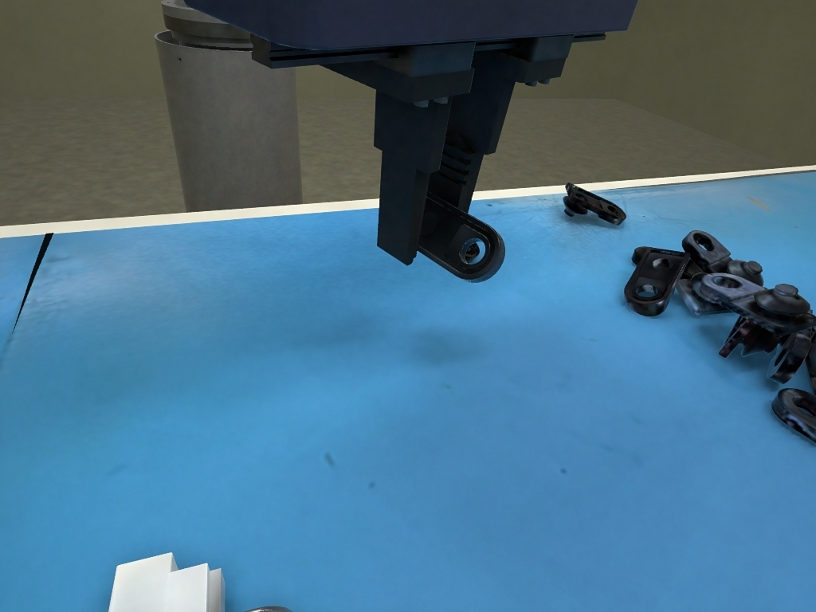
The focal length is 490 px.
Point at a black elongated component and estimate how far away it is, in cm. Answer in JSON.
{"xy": [448, 229], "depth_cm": 17.7}
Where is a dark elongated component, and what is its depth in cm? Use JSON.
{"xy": [769, 304], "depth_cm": 20.1}
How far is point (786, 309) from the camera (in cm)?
19.7
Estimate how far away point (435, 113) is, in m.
0.14
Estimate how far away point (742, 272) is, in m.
0.24
